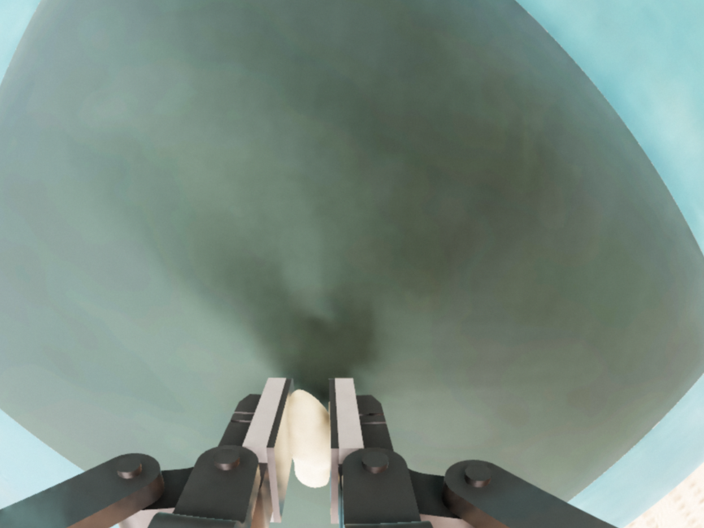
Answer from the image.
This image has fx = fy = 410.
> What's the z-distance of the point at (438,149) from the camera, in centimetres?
The point at (438,149) sits about 10.3 cm away.
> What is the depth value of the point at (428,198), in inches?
Estimated at 4.2 in.
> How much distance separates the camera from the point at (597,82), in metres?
Approximately 0.099 m.
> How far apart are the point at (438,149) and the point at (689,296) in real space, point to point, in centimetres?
Looks like 12.1 cm.
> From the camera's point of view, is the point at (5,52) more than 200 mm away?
no
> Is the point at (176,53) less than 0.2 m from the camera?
yes
